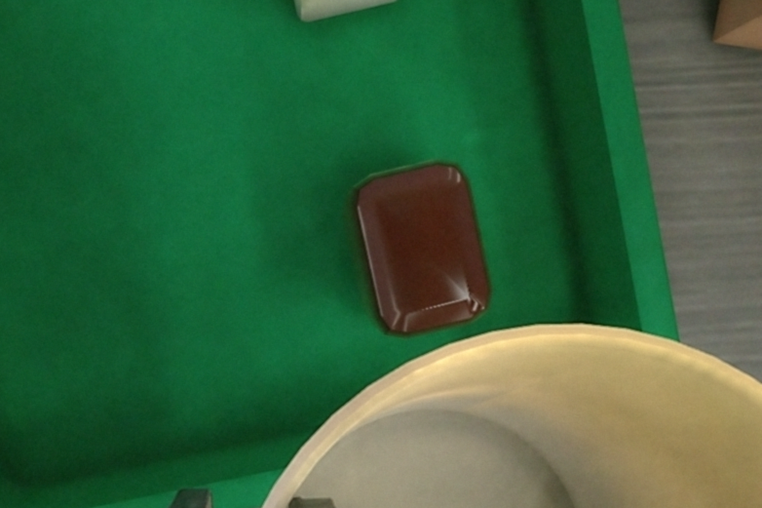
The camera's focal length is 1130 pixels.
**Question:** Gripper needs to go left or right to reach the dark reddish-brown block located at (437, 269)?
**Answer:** My answer: right.

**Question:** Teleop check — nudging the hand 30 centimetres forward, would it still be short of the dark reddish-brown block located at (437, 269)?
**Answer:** Nope

